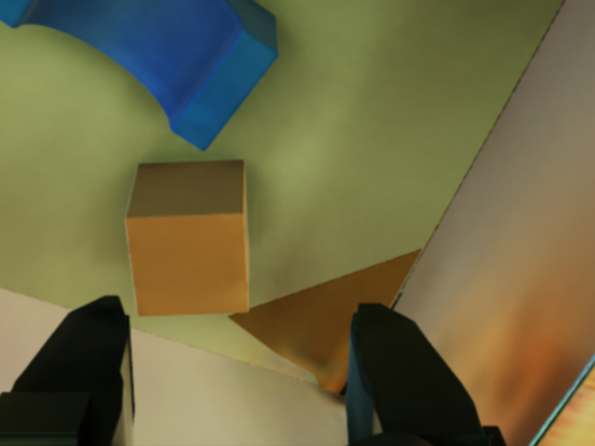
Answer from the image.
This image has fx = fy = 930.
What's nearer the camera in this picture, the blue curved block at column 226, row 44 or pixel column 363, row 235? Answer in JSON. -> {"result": "blue curved block at column 226, row 44"}
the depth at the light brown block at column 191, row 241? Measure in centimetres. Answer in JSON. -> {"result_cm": 22.6}
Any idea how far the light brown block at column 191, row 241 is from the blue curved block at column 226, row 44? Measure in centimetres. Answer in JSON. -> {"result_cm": 4.9}
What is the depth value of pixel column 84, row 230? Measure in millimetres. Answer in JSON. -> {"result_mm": 259}
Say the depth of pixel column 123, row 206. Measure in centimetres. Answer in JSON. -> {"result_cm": 25.6}
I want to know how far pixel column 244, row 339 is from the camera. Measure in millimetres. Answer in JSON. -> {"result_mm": 280}
